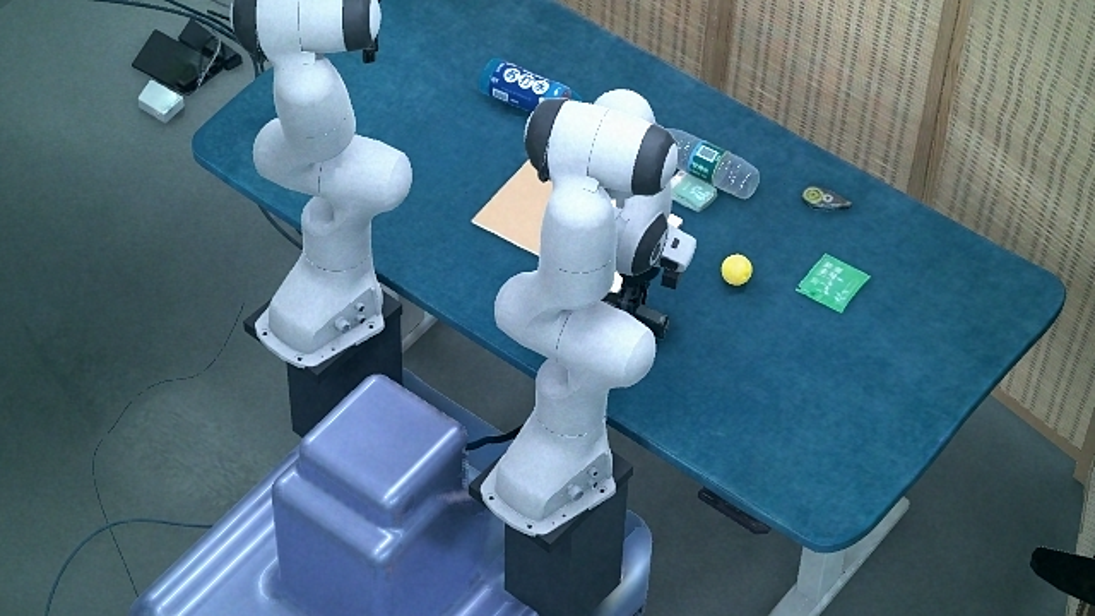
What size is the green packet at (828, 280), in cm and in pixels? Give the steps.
True size ≈ 8.8 cm
Edge pixels: (809, 271), (855, 294)
Apparent size = √((855 - 809)² + (294 - 271)²) = 51 px
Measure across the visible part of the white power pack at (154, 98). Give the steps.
True size ≈ 9.1 cm
Edge pixels: (142, 91), (177, 112)
Apparent size = √((177 - 142)² + (112 - 91)²) = 41 px
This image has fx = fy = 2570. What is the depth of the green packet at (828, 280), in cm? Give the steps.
Distance from the camera = focal length × true size / apparent size = 2570 × 8.8 / 51 = 443.5 cm
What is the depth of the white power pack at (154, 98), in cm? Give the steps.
Distance from the camera = focal length × true size / apparent size = 2570 × 9.1 / 41 = 570.4 cm
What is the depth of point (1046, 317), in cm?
431.6
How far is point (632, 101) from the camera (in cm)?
368.5
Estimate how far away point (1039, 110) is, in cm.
447.9
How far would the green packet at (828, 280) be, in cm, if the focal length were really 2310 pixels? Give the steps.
Distance from the camera = focal length × true size / apparent size = 2310 × 8.8 / 51 = 398.6 cm
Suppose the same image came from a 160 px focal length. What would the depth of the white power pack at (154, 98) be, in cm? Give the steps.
Distance from the camera = focal length × true size / apparent size = 160 × 9.1 / 41 = 35.5 cm
